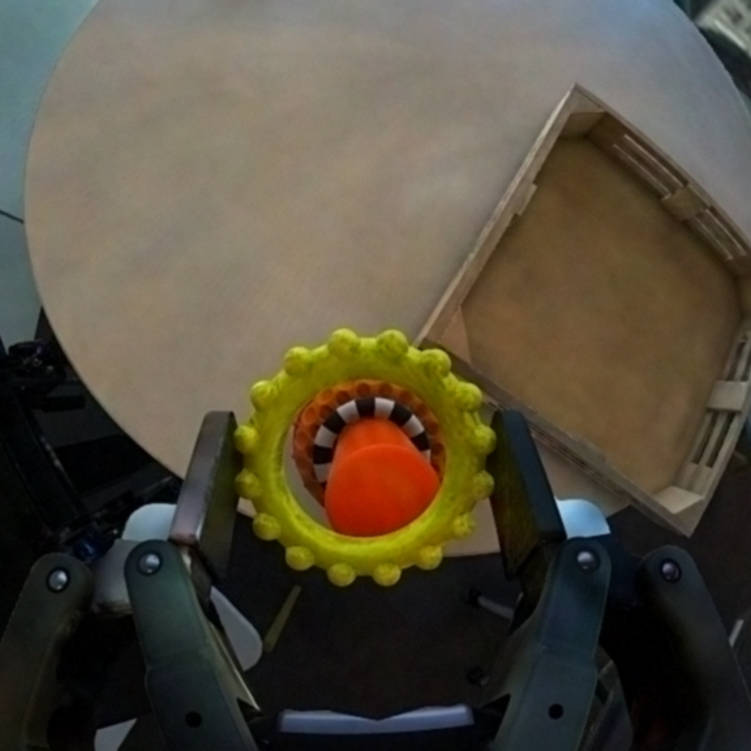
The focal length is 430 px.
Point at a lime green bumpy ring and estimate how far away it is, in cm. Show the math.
Position in the image: (279, 397)
Opposite edges: (242, 457), (485, 457)
Size in the image = 485 - 242 = 243 px
Actual size: about 6.0 cm
Distance = focal length * actual size / size in the image = 430 * 6.0 / 243 = 10.6 cm
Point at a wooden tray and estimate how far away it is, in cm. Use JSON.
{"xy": [617, 286], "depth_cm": 32.3}
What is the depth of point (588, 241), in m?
0.323
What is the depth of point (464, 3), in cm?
32.8
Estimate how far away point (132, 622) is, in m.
0.066
